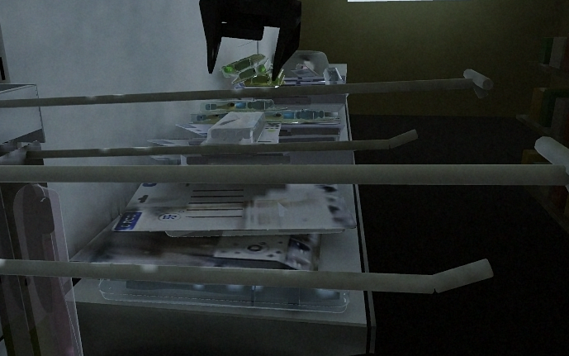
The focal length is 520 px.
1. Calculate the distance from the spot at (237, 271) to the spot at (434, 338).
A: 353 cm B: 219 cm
B
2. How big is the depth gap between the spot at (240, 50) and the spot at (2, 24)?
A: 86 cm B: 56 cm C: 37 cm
A
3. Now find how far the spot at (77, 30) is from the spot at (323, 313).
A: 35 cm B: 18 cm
A
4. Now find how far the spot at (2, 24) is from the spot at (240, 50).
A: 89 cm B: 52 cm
A
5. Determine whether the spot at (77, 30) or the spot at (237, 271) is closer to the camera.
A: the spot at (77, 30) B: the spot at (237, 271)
B
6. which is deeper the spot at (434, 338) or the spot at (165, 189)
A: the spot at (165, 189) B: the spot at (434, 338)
B
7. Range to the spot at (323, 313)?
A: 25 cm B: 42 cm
B
